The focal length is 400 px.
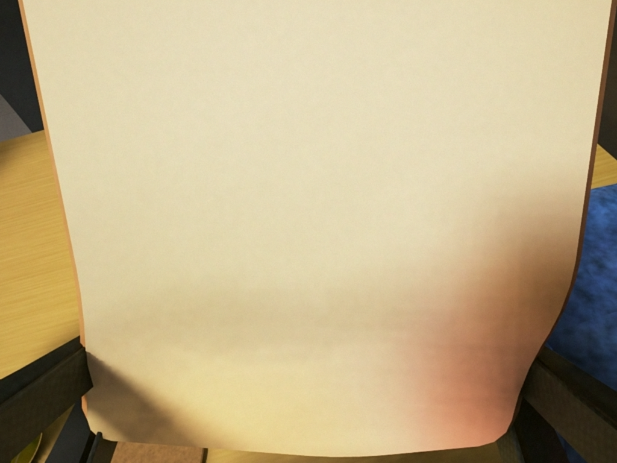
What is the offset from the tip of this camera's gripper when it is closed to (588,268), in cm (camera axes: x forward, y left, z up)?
(17.6, -19.2, 0.2)

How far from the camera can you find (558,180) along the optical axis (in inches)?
2.71

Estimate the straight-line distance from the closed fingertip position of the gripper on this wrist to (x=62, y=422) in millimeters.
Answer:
298

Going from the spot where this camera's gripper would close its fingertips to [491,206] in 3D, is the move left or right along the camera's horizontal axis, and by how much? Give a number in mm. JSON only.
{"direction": "right", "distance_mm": 33}

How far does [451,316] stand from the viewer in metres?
0.08

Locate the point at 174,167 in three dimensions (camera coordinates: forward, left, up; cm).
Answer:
(7.0, 2.4, 1.1)

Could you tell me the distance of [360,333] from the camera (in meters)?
0.08

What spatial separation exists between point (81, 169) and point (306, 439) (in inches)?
2.71

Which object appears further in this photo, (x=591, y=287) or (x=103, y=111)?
(x=591, y=287)

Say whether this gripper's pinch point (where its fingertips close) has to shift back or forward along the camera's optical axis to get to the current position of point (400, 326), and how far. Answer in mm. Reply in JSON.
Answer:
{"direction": "back", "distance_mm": 21}

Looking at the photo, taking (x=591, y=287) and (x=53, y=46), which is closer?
(x=53, y=46)

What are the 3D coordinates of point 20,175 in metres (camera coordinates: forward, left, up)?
(0.523, 0.376, 0.073)

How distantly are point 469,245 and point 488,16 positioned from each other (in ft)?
0.12

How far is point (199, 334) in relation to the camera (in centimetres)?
7.9

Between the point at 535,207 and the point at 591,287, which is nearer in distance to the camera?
the point at 535,207

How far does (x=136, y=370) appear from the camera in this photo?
0.08m

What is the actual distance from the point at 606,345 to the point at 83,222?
11.37 inches

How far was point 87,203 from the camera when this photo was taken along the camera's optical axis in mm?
73

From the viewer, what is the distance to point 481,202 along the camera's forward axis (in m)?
0.07

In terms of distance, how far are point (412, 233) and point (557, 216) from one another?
0.03 meters

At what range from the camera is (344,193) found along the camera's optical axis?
7.1cm

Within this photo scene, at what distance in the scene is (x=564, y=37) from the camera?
6.3 centimetres

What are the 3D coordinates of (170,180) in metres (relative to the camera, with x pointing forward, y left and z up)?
(0.071, 0.024, 0.009)

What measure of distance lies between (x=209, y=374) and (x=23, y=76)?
3.493 feet

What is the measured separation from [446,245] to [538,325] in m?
0.02
